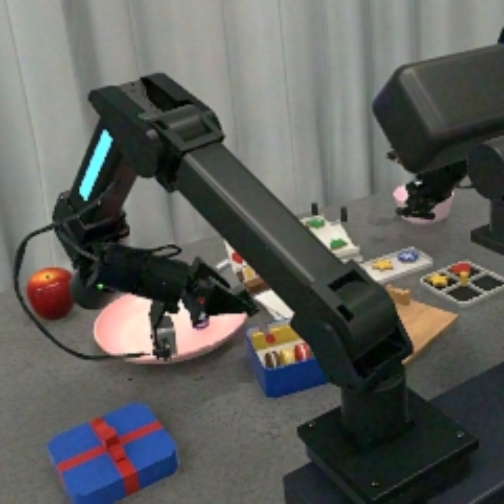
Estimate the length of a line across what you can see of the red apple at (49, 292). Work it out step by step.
True size ≈ 8.8 cm
Edges: (47, 267), (52, 321)
Size in the image = √((52 − 47)² + (321 − 267)²) = 54 px
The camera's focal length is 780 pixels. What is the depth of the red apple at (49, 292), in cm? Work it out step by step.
Depth = focal length × true size / size in the image = 780 × 8.8 / 54 = 127.1 cm
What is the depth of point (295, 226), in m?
0.731
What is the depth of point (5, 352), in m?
1.199
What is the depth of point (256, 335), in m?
1.129
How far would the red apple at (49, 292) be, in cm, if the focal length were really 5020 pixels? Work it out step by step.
Depth = focal length × true size / size in the image = 5020 × 8.8 / 54 = 818.1 cm
